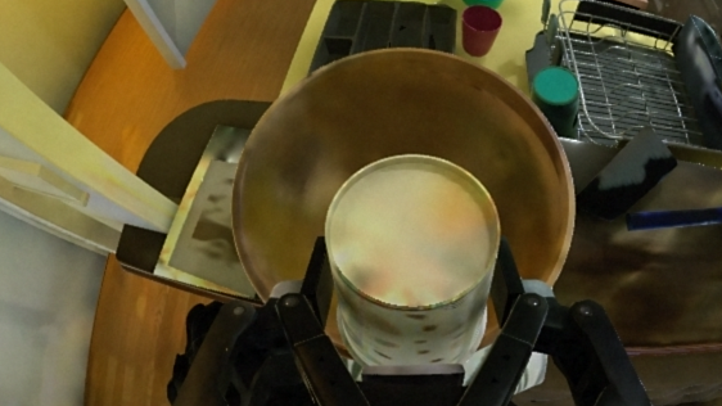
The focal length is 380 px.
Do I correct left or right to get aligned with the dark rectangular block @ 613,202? Right.
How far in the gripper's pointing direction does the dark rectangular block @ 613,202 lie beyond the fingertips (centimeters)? 18.7 centimeters.
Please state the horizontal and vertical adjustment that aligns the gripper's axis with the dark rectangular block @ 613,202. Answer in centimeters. 23.1 centimeters to the right, 9.6 centimeters down.
